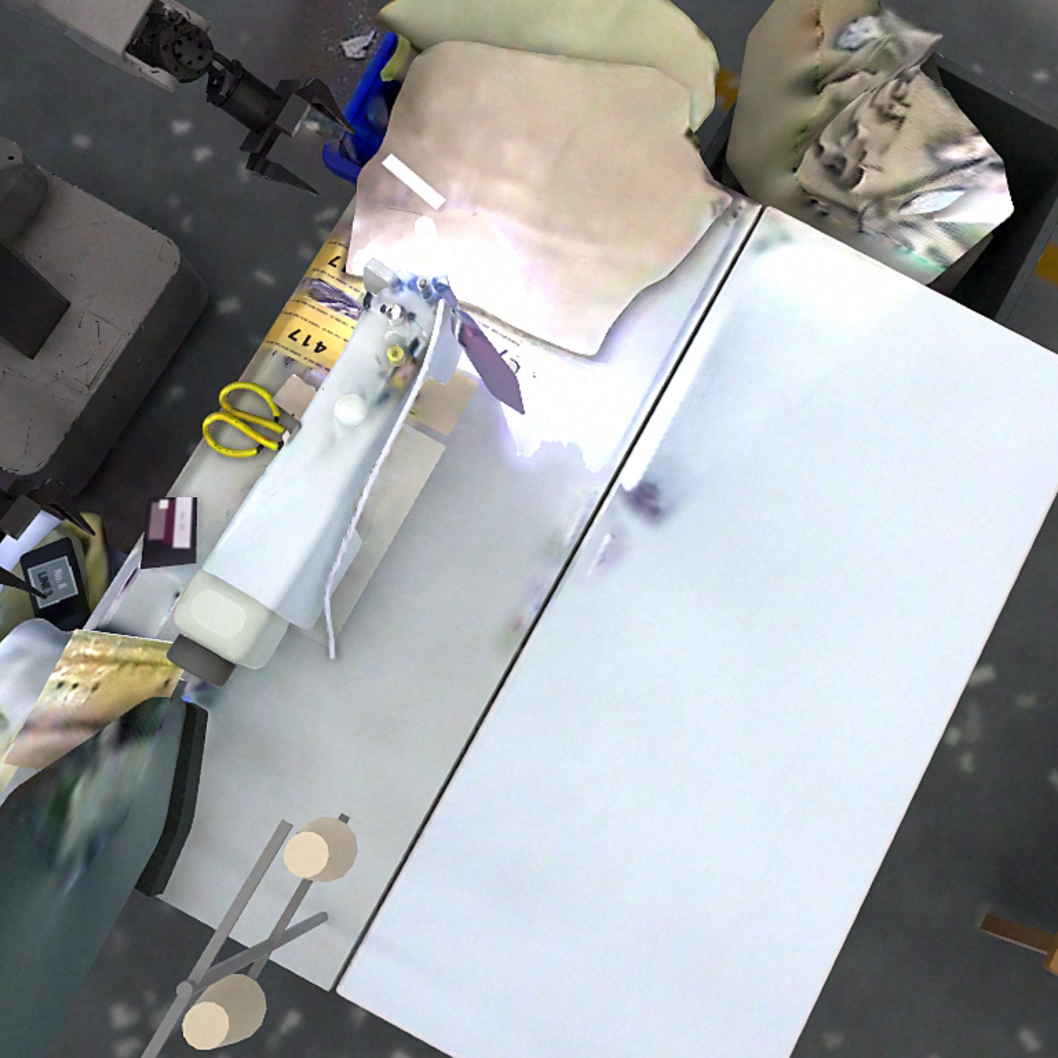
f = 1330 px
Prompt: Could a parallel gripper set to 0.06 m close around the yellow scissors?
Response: Nope.

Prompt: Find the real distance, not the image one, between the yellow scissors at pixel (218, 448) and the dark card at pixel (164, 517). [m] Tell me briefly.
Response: About 0.11 m.

